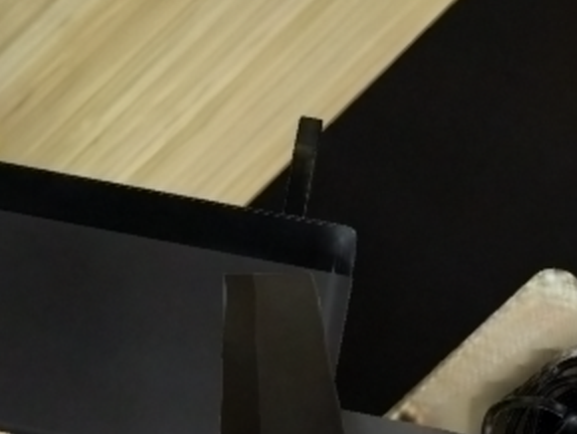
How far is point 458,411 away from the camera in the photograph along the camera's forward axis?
2.417 ft

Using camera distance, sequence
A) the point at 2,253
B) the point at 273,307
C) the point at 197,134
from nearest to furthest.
the point at 273,307
the point at 2,253
the point at 197,134

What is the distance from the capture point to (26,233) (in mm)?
146

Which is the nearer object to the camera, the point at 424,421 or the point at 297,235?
the point at 297,235

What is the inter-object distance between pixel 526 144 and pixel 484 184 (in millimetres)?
71

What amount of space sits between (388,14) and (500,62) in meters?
0.829

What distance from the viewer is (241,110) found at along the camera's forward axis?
71.8cm

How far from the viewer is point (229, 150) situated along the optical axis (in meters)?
0.716

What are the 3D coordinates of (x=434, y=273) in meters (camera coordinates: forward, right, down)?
(1.501, 0.178, 0.069)

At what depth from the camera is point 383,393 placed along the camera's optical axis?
4.882 feet

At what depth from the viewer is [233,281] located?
10.0 cm

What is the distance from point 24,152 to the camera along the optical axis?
716 millimetres

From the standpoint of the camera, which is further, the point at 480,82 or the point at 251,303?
the point at 480,82

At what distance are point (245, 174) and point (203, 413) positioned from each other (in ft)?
1.880

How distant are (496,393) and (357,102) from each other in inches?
32.38

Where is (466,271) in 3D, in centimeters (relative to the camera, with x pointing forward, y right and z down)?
(150.0, 21.6, 6.7)

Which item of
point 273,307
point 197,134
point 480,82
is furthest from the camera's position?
point 480,82

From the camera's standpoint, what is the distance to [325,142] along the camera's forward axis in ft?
4.977

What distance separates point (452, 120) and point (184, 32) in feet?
2.750

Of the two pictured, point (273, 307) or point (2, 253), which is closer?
point (273, 307)

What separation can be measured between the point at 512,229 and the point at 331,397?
145.3 centimetres

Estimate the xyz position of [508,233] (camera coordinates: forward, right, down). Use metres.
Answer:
(1.504, 0.267, 0.021)

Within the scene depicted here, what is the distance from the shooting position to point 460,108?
4.983 ft
